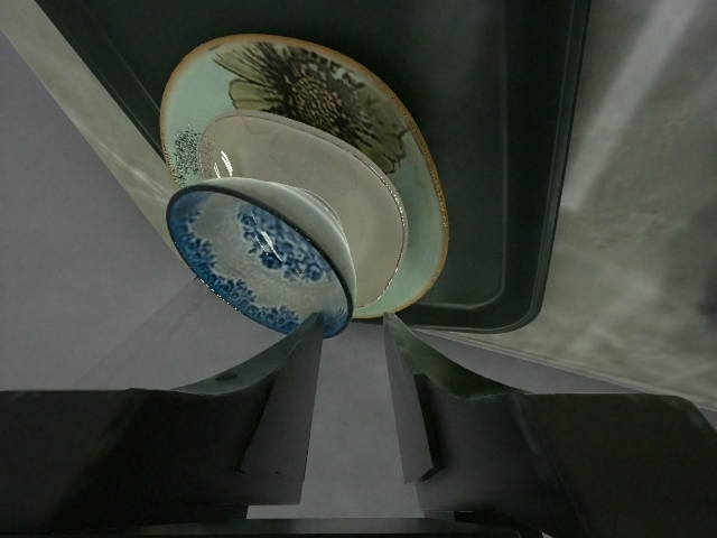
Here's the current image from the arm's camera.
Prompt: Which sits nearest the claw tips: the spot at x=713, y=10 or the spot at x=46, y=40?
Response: the spot at x=713, y=10

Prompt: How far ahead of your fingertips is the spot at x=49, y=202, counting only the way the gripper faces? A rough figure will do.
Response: about 13 cm

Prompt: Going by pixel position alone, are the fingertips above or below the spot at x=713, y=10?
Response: below

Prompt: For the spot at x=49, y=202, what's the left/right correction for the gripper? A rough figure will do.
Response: 29 cm to the left

